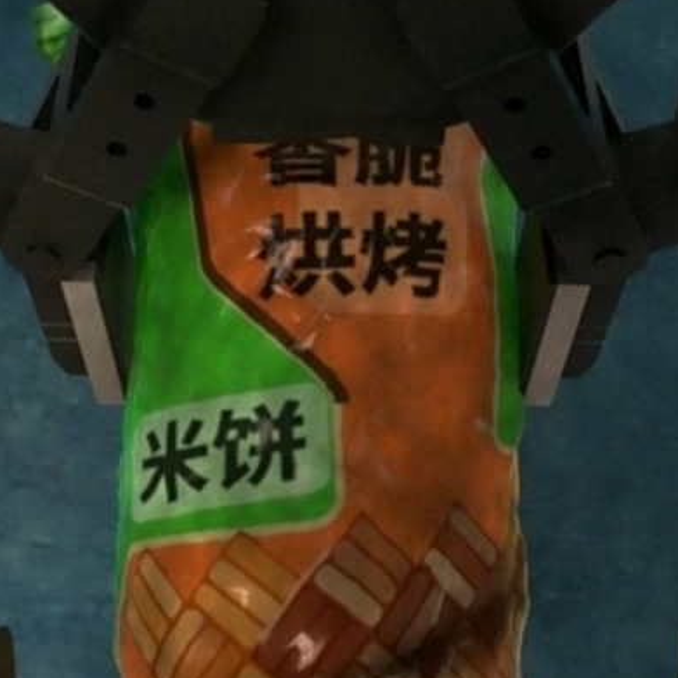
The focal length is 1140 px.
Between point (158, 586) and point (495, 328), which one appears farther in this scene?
point (495, 328)

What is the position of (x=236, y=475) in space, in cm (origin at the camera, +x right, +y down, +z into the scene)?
(-1.5, 2.0, 16.8)

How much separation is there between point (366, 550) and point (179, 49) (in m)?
0.077

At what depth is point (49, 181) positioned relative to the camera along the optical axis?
0.514ft

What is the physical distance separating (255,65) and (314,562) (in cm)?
7.1

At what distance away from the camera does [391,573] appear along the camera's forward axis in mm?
169

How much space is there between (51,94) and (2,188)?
1.6cm

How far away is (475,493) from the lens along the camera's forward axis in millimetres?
185

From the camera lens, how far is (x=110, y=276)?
18.1 cm

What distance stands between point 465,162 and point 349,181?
0.086 ft

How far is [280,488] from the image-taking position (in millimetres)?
167

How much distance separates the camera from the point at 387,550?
0.557 ft

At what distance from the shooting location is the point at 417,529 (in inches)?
6.85

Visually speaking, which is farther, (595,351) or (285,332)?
(595,351)

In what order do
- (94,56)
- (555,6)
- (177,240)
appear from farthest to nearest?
(177,240) > (94,56) > (555,6)

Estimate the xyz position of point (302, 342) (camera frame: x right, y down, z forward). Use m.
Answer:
(-0.005, 0.001, 0.171)

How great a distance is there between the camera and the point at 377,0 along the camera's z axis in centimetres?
13.5

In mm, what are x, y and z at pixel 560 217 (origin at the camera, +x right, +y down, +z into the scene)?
(31, -17, 163)

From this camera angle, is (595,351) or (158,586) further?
(595,351)

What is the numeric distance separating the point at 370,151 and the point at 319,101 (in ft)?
0.123

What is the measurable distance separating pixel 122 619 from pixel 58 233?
0.063m

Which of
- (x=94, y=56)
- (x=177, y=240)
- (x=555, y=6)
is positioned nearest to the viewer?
(x=555, y=6)

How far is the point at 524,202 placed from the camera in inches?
6.04
